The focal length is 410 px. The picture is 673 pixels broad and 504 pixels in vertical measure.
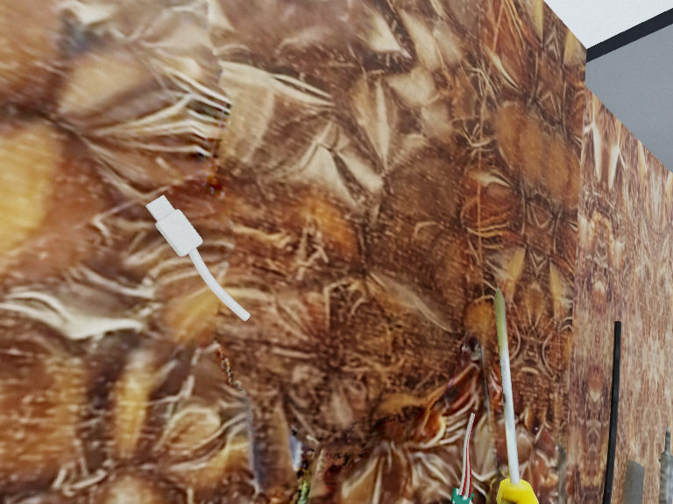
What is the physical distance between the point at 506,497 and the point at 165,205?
8.24 inches

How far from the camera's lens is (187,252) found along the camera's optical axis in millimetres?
136

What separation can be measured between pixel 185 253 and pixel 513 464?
191mm

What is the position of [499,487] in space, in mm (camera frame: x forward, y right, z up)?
(212, 84, -122)

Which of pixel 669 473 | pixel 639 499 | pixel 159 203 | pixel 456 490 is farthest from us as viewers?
pixel 669 473

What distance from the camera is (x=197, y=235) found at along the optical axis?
13.8 cm

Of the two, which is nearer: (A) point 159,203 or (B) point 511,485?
(A) point 159,203

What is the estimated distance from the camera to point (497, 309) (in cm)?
21.7

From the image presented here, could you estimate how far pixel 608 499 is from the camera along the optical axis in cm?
31.8

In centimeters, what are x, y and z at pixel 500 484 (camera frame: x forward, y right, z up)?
(21.2, 8.5, -12.0)

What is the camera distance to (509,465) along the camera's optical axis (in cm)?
21.0

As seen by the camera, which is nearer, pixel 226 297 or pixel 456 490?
pixel 226 297

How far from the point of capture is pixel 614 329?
1.193ft

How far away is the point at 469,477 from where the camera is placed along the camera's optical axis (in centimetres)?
20.1

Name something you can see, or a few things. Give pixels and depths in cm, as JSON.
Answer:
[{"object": "grey flat metal file", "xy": [636, 493], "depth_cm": 34.5}, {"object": "white usb plug", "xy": [181, 243], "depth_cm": 13.5}, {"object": "black cord", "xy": [611, 441], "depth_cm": 33.3}]

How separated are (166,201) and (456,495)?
18.5cm

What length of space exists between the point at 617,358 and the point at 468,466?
234mm

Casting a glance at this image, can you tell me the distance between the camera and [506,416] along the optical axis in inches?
8.33
